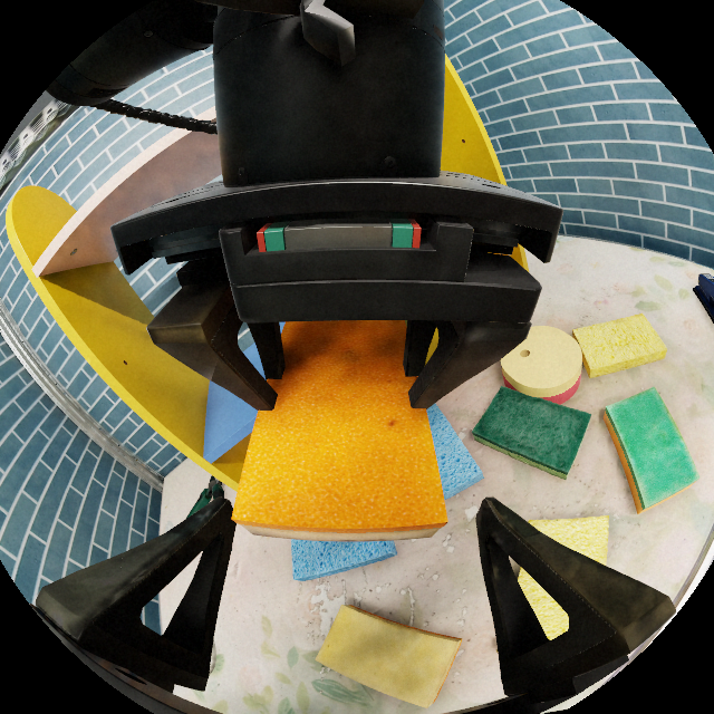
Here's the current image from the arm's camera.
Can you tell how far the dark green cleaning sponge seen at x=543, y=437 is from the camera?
That's 228 millimetres.
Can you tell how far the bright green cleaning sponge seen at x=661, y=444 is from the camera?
That's 140 millimetres.
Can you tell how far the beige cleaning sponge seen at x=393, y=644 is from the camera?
That's 147 millimetres.
